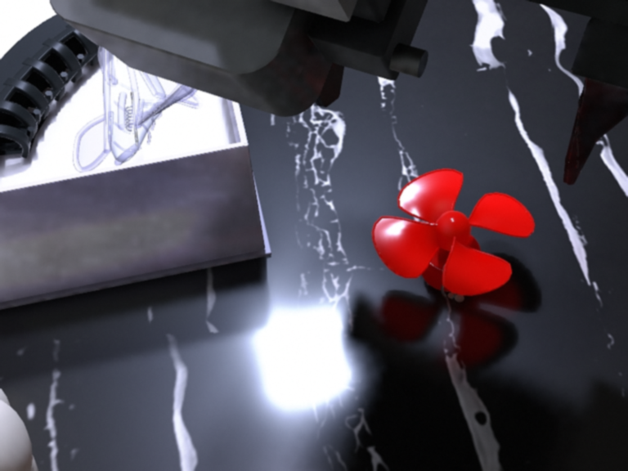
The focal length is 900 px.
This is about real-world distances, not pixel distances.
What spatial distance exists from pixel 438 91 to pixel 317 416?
168 millimetres

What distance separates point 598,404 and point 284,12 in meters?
0.217

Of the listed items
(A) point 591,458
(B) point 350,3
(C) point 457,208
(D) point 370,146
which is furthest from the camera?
(D) point 370,146

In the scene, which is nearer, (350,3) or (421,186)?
(350,3)

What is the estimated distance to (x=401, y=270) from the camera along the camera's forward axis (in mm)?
314

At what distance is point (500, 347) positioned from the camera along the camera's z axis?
31.8 centimetres

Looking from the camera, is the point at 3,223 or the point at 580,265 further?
the point at 580,265

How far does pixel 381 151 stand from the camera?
0.381 meters

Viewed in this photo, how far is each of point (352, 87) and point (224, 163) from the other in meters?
0.118

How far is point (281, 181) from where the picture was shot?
37.3 centimetres

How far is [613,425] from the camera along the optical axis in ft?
0.972

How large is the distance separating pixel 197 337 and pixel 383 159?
11.2 centimetres

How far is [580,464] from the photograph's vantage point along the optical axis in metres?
0.289

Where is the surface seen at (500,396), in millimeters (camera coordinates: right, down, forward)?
(63, 55, 306)

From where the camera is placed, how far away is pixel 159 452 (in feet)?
0.984

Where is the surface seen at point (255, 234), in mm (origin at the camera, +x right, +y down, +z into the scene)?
(-22, 0, 340)

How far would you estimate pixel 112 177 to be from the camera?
0.992ft
